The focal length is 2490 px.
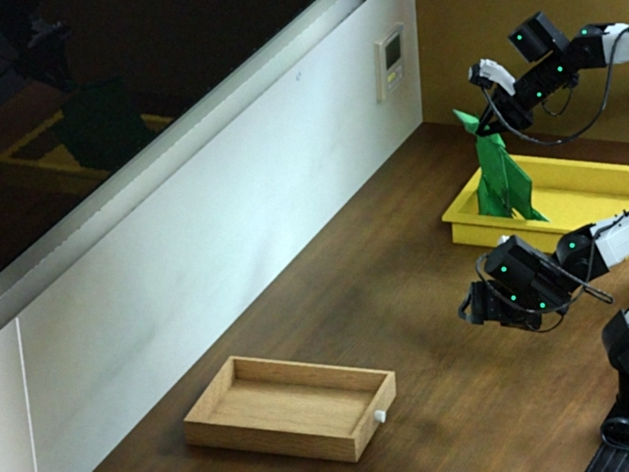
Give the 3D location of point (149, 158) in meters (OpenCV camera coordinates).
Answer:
(-0.269, -0.126, 4.060)

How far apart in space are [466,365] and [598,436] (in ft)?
1.056

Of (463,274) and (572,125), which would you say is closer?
(463,274)

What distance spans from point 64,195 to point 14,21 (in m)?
0.324

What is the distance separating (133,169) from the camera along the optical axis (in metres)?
4.010

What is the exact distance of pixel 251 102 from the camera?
4.412 m

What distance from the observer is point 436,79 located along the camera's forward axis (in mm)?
5030

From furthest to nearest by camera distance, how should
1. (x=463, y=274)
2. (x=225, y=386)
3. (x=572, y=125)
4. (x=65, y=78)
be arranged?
(x=572, y=125) → (x=463, y=274) → (x=225, y=386) → (x=65, y=78)

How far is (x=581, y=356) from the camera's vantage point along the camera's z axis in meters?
4.137

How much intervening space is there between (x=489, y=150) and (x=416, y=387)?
0.553m

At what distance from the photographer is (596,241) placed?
147.93 inches

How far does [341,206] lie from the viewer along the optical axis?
4.737 meters

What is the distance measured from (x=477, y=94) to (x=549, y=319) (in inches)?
33.98

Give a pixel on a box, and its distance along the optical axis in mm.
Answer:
[319, 419], 3997 mm

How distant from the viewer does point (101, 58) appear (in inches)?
152.96

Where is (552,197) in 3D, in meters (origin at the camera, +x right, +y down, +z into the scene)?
(0.449, -0.073, 4.705)

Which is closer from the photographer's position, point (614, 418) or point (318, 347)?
point (614, 418)

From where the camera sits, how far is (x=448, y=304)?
14.243 feet
